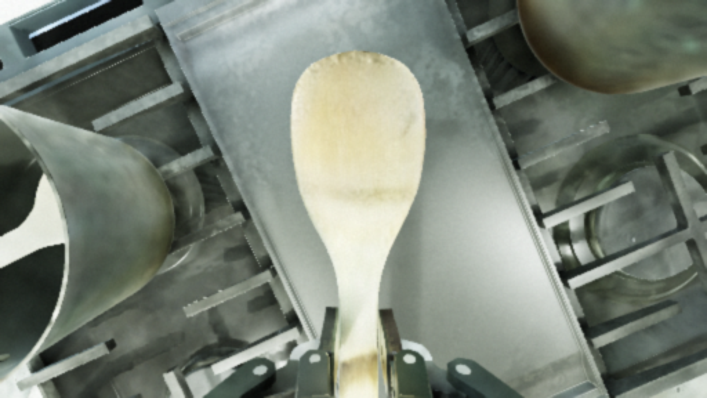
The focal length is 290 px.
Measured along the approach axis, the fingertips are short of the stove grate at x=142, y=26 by 12.5 centimeters.
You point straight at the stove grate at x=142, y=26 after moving 18.4 centimeters to the left and 19.9 centimeters up.
